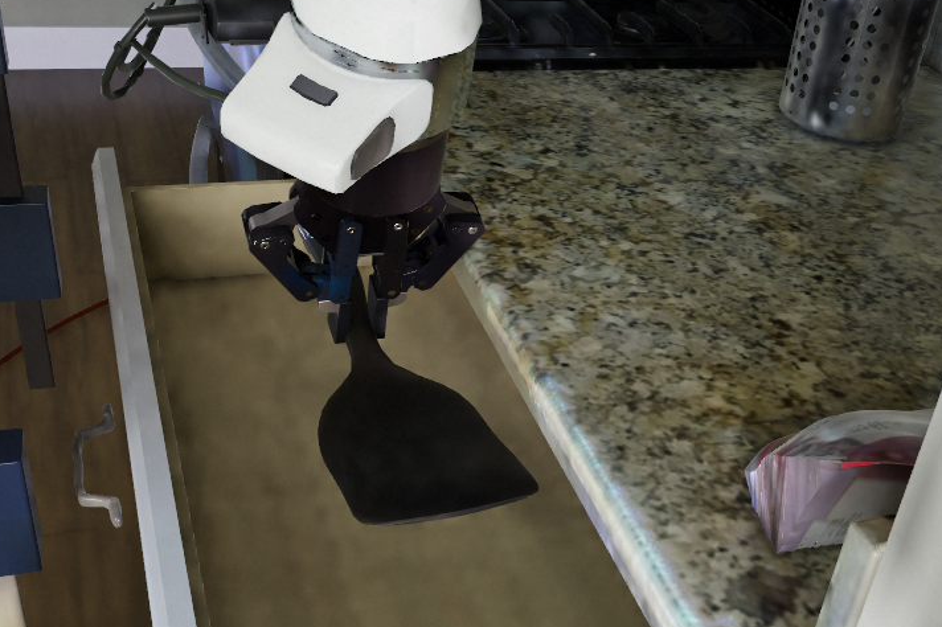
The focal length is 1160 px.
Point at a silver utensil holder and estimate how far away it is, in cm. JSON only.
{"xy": [831, 13], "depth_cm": 102.0}
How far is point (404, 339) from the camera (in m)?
1.009
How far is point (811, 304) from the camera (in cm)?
81.3
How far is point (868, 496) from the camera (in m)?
0.564
